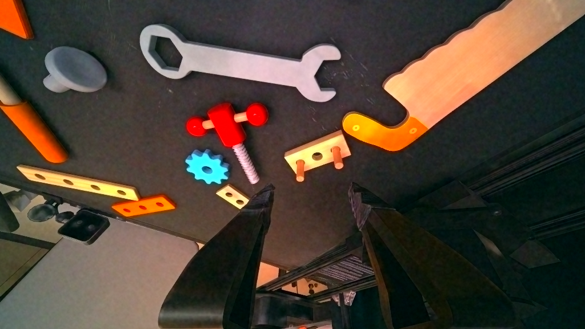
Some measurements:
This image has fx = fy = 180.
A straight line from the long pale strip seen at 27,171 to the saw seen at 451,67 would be 52.2 cm long.
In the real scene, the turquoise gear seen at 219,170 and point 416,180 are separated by 25.7 cm, point to point.
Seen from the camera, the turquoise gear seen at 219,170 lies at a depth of 23.1 cm.
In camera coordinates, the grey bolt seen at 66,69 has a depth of 14.1 cm.
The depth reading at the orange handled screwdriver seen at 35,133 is 19.9 cm.
